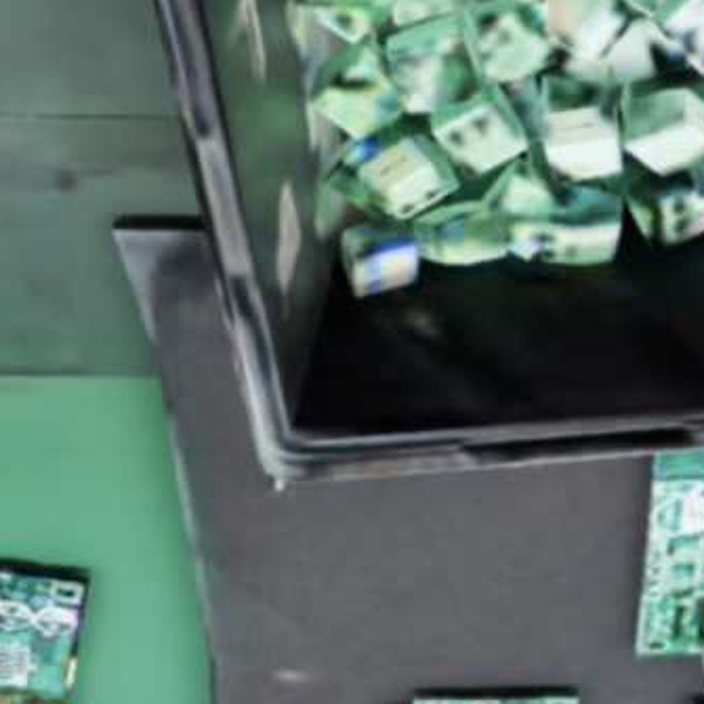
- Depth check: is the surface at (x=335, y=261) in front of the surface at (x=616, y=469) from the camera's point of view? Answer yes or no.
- yes
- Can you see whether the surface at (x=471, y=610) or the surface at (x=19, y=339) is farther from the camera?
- the surface at (x=471, y=610)
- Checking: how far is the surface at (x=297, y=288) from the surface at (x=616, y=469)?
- 4.1 in
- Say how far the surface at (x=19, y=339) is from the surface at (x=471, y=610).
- 4.7 in
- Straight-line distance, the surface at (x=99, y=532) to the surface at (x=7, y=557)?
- 0.9 in
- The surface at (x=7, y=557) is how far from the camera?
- 13.4 in
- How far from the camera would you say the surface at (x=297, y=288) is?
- 9.2 in
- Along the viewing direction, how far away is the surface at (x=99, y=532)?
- 13.2 in
